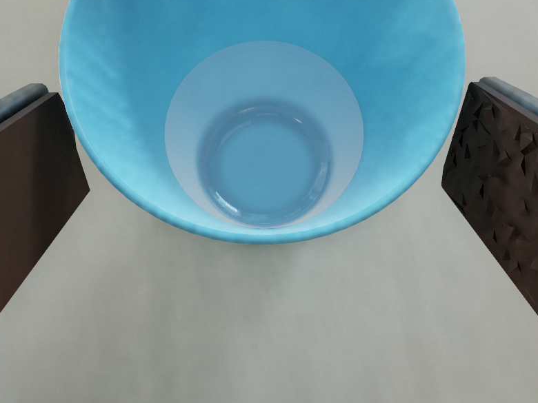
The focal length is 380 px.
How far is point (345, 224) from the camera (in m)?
0.06
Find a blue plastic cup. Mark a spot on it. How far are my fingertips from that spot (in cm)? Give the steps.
Where the fingertips would meet: at (264, 139), depth ≈ 8.6 cm
Blue plastic cup: at (321, 51), depth ≈ 11.5 cm
Forward = object depth − fingertip depth = 11.5 − 8.6 = 2.9 cm
Right of the fingertips ≈ 1.7 cm
Down from the fingertips ≈ -3.2 cm
Distance = √(forward² + right² + down²) = √(2.9² + 1.7² + (-3.2)²) = 4.6 cm
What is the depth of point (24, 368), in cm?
13.6
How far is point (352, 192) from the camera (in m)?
0.10
